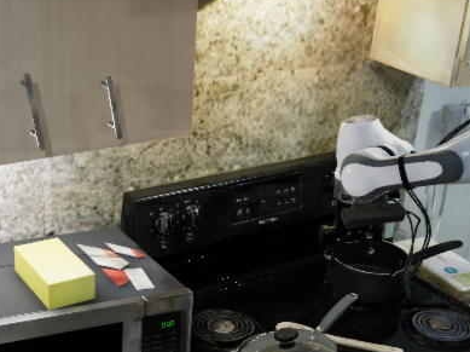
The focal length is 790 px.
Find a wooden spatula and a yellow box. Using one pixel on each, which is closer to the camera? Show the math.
Wooden spatula: pixel (336, 339), depth ≈ 182.4 cm
Yellow box: pixel (52, 270), depth ≈ 146.9 cm
Compare the depths: 146.9 < 182.4
Answer: yellow box
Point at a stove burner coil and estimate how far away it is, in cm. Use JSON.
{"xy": [221, 319], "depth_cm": 185.9}
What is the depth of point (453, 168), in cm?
139.0
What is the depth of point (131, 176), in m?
1.856
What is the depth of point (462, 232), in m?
2.825
